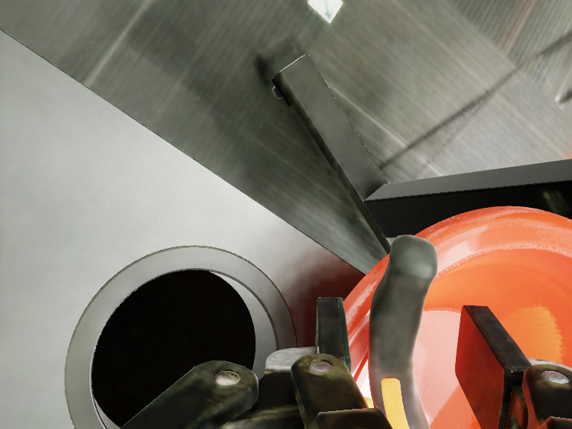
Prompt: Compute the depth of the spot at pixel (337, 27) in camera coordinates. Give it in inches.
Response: 41.7 inches.

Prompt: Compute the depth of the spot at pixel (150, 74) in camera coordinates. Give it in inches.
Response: 36.7 inches.

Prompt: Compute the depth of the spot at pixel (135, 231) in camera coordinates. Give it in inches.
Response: 8.3 inches.

